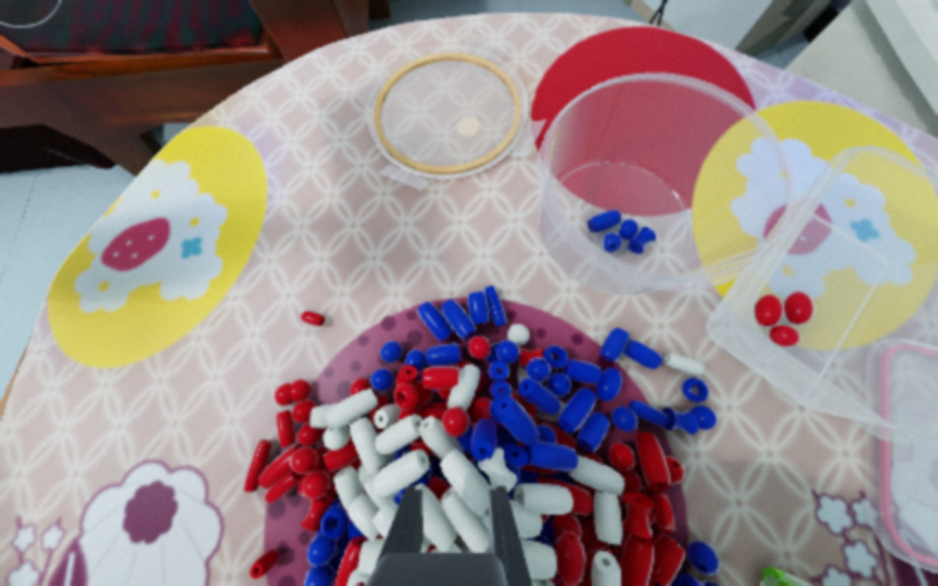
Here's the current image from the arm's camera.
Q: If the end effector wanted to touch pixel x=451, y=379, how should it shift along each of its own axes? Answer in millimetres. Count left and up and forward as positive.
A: 6, 32, 72
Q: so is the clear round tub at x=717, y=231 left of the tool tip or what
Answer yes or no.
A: no
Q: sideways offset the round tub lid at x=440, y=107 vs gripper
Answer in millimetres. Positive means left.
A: 22
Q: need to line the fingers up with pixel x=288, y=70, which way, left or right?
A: left
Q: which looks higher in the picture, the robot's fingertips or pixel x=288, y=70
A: pixel x=288, y=70
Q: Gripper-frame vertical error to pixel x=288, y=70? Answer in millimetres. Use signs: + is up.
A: 315
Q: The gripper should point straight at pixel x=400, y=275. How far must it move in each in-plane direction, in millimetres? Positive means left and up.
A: 52, 100
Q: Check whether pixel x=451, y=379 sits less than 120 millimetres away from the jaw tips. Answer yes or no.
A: yes
